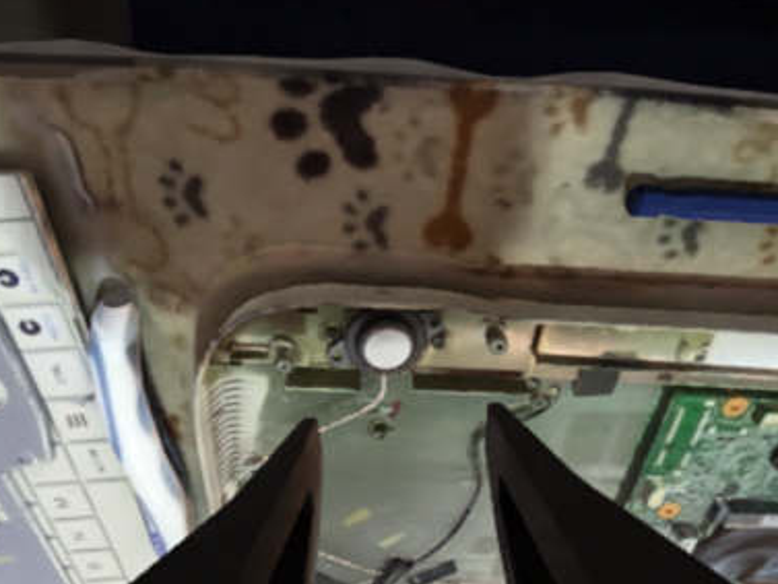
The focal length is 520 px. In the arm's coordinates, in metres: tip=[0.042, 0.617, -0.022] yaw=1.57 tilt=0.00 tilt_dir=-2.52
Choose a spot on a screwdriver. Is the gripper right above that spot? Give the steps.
Screwdriver: at (715, 201)
Where the gripper would land: (400, 361)
Error right in the picture ≈ 0.077 m
Error up in the picture ≈ 0.037 m
Picture right, in the arm's axes = (cos(yaw), sin(yaw)) = (cos(1.57), sin(1.57)) = (0.001, 1.000)
Picture up, in the arm's axes = (-sin(yaw), cos(yaw)) = (-1.000, 0.001)
Move = error right * picture right + error up * picture up = 0.077 * (0.001, 1.000) + 0.037 * (-1.000, 0.001) = (-0.037, 0.077) m
Target = tip + move = (0.042, 0.617) + (-0.037, 0.077) = (0.005, 0.694) m
Length of the move = sqrt((-0.037)^2 + 0.077^2) = 0.085 m
Lined up (within 0.02 m)? 0.085 >= 0.02, so no
